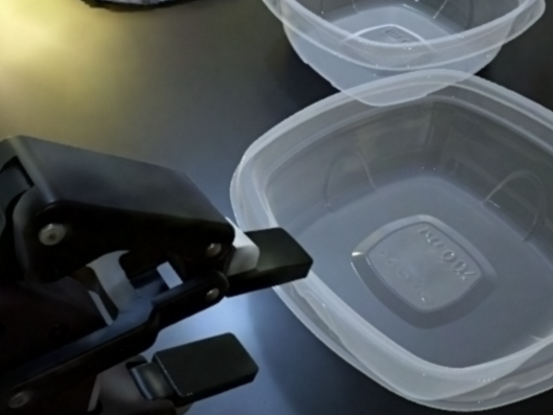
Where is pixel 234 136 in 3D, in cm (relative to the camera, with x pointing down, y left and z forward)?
(-4.6, 2.7, 38.5)

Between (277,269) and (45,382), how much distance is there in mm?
78

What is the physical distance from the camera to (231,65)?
0.441 metres

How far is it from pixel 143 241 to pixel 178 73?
0.315 m

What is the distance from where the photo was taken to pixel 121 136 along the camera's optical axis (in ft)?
1.263

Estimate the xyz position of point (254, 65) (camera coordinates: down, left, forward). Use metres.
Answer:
(-0.105, 0.017, 0.441)

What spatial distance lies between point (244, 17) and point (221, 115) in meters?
0.130

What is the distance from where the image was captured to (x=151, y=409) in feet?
0.641

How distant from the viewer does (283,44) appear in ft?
1.510

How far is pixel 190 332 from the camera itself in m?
0.284

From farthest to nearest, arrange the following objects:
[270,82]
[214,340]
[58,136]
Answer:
[270,82] > [58,136] > [214,340]

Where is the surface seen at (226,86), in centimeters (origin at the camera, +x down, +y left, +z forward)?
(-8.6, 3.6, 42.3)

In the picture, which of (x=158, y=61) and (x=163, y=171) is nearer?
(x=163, y=171)

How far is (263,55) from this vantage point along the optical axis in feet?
1.474

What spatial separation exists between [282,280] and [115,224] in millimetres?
80

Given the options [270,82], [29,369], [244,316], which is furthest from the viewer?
[270,82]

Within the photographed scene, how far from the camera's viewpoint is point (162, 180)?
0.511 feet

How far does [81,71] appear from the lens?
436 mm

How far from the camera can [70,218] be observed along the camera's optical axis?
12.2cm

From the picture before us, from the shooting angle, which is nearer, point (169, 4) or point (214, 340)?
point (214, 340)

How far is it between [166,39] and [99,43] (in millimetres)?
52

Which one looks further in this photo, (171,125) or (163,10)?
(163,10)

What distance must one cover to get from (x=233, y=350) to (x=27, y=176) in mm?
129
